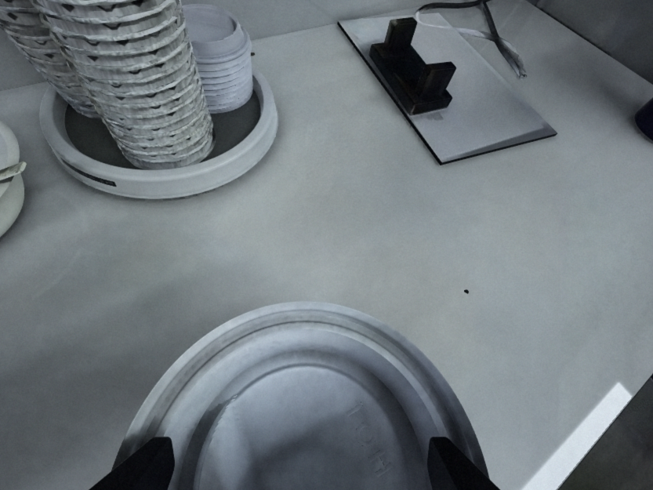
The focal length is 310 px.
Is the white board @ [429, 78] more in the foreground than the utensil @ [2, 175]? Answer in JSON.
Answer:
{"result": false}
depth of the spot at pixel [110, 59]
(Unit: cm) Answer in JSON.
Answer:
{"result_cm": 20.6}
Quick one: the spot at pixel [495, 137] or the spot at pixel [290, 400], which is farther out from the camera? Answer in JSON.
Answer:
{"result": "spot at pixel [495, 137]"}
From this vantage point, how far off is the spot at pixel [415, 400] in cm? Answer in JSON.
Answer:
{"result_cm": 9.1}
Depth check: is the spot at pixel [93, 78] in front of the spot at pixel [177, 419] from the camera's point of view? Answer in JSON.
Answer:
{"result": false}
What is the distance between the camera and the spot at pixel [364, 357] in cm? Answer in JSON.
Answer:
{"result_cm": 10.2}
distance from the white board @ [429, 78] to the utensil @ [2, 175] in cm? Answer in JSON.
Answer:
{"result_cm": 41.6}
